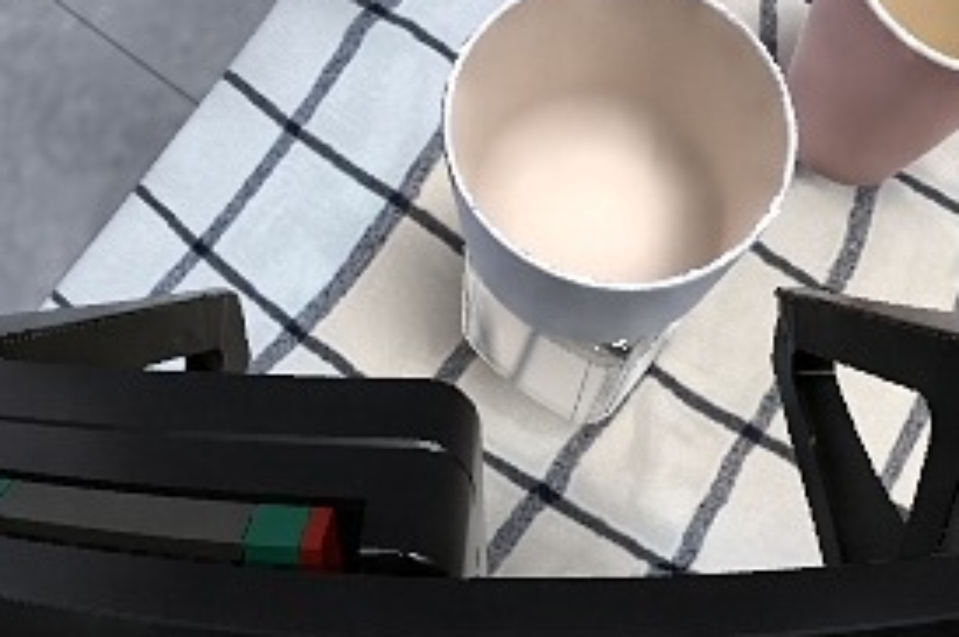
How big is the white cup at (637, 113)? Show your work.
Real span: about 7.5 cm
Edge pixels: (479, 272), (734, 17)
Apparent span = sqrt((734 - 479)^2 + (272 - 17)^2) = 361 px
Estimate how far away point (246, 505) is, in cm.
5.4
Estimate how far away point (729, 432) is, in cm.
30.6
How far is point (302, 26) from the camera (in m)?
0.346
